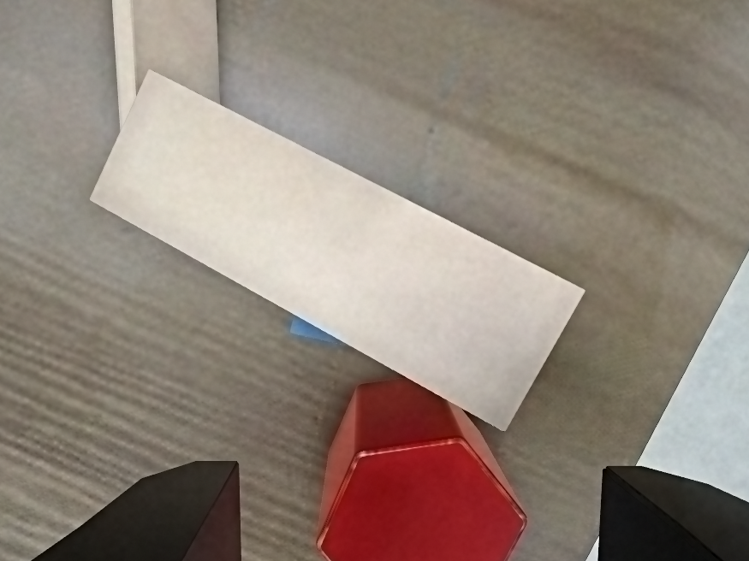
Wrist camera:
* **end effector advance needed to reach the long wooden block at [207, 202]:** 2.7 cm
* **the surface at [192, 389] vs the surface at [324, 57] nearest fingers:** the surface at [192, 389]
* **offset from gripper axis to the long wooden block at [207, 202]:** 3.8 cm to the left, 5.0 cm up
